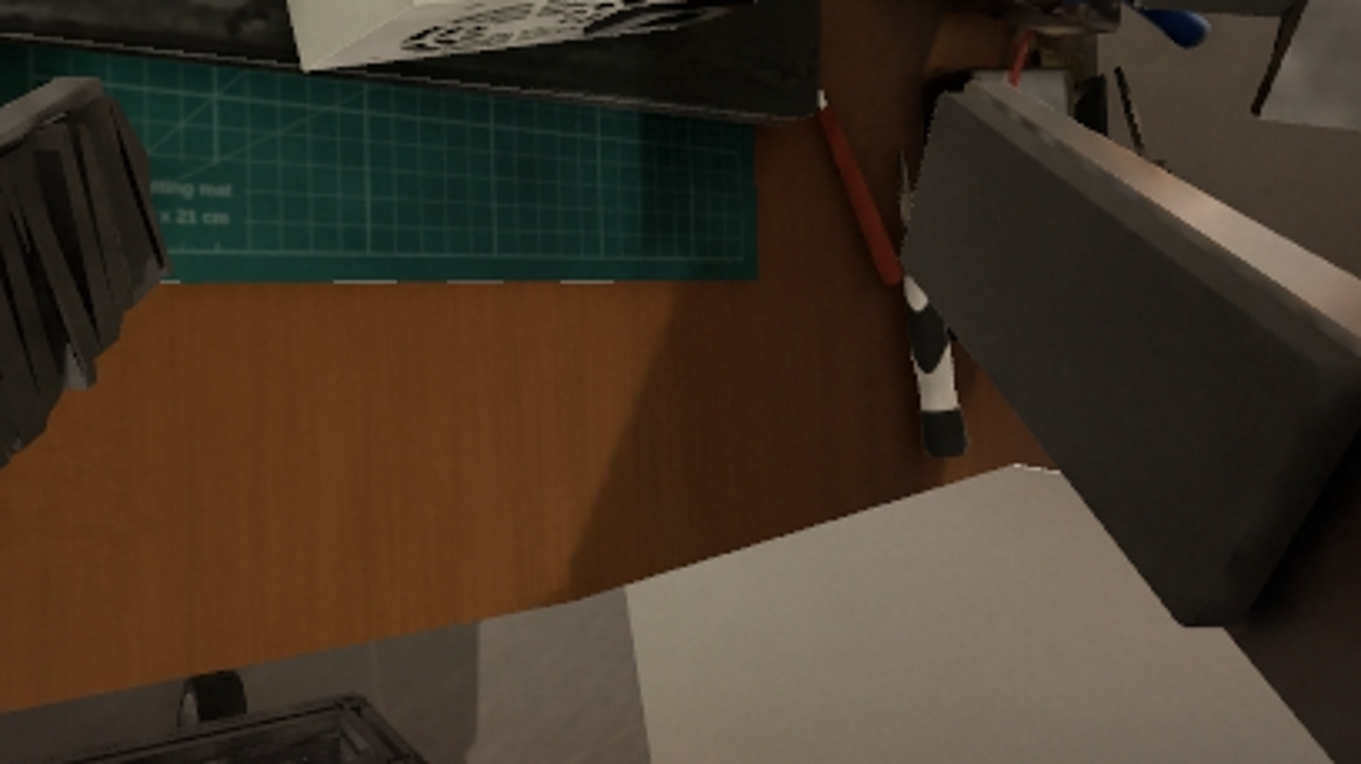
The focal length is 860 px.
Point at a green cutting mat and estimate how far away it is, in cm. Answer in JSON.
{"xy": [648, 198], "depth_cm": 36.9}
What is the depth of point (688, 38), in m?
0.353
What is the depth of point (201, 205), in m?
0.270
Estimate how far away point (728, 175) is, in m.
0.395
